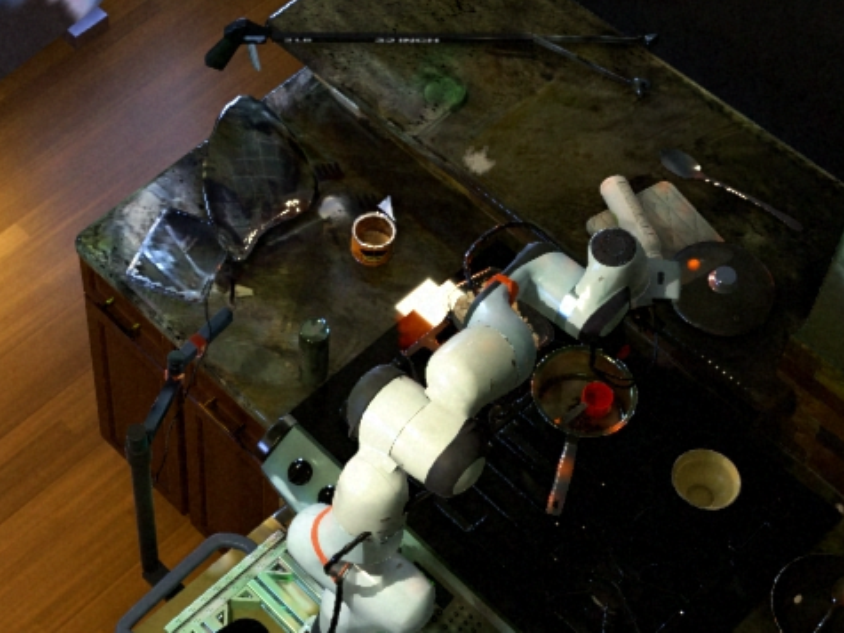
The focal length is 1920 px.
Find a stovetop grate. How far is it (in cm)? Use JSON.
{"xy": [587, 525], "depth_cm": 327.0}
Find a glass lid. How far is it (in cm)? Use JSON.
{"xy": [727, 299], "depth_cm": 334.6}
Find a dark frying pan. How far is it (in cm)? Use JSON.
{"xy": [812, 591], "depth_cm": 321.7}
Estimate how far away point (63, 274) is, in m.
4.77
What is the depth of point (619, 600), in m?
3.19
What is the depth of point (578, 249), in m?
3.46
